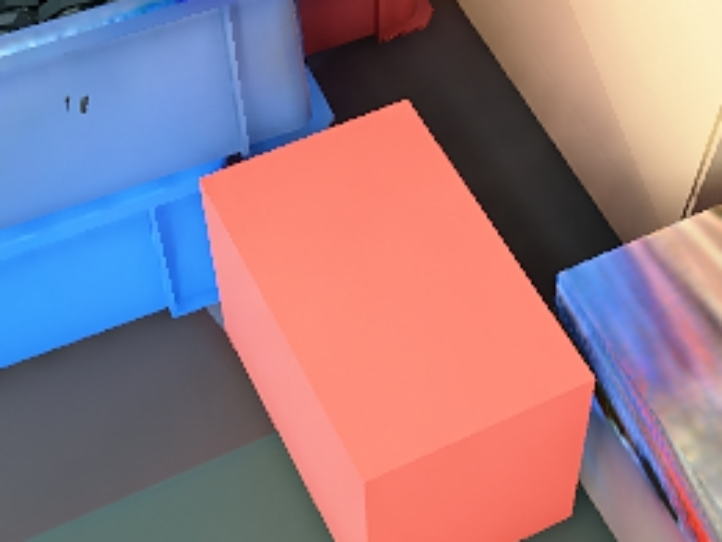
Estimate depth: the red box at column 427, row 327.
Answer:
49.8 cm.
Can you tell how far the point at column 78, row 327 is from the camera?
Answer:
60.7 cm.
Find the depth of the point at column 380, row 120.
Answer:
54.9 cm.
